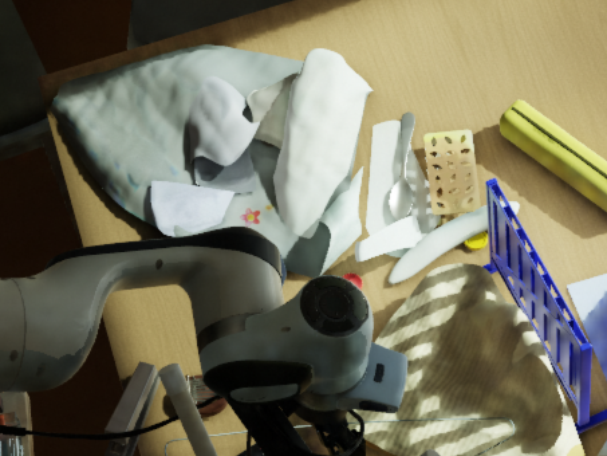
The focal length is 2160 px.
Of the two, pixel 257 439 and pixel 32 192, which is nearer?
pixel 257 439

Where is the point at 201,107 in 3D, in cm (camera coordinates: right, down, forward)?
(-14.1, -16.6, 300.3)

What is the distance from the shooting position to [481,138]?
3.00 metres

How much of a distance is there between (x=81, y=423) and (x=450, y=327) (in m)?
1.04

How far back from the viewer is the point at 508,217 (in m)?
2.66

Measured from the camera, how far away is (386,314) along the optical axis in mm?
2883

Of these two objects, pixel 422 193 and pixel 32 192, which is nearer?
pixel 422 193

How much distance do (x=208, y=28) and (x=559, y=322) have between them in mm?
780

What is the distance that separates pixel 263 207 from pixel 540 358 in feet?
1.56

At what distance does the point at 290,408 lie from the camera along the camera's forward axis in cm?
229.8

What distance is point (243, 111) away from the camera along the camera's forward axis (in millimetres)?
3033

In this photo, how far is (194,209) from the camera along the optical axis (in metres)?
2.96

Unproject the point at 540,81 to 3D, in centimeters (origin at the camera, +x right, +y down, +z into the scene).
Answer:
(33.2, -20.6, 303.4)

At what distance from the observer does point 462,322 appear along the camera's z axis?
281.6 cm

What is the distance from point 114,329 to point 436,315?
17.14 inches

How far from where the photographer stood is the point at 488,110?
3019 millimetres

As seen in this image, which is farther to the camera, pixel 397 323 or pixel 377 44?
pixel 377 44
